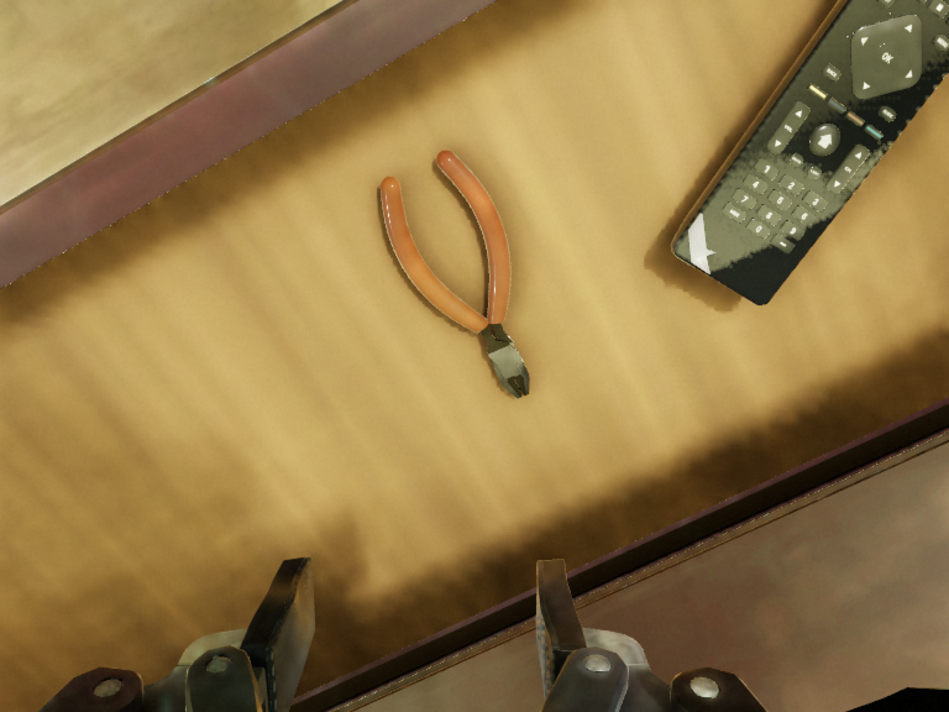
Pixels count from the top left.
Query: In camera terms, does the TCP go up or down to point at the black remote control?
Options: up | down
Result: up
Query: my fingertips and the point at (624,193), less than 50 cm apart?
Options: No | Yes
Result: Yes
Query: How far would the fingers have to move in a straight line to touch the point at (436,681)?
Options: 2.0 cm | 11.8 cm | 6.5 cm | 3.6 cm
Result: 11.8 cm
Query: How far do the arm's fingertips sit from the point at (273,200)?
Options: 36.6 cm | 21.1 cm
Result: 21.1 cm
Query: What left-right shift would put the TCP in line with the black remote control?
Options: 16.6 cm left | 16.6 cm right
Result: 16.6 cm right
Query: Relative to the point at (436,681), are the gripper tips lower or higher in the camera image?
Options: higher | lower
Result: higher
